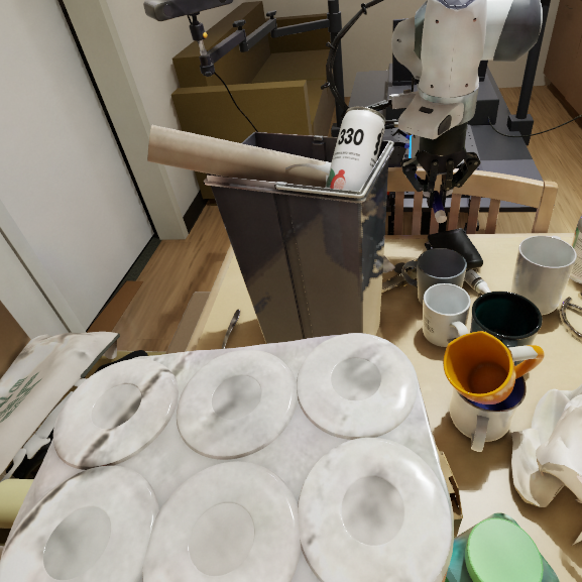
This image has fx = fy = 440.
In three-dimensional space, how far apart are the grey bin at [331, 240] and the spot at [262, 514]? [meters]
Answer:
They're about 0.341 m apart.
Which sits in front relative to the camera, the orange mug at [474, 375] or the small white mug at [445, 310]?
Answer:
the orange mug
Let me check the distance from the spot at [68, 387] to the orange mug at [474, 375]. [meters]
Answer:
Roughly 0.882 m in a straight line.
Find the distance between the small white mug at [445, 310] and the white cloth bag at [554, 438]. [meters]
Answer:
roughly 0.297 m
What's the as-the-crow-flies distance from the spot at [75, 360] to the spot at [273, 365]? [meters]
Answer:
Approximately 0.850 m.
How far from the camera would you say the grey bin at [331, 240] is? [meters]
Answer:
0.567 m.
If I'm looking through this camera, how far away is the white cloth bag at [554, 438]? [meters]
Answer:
That's 0.538 m.
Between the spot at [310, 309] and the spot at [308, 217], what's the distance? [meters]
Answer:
The distance is about 0.180 m.
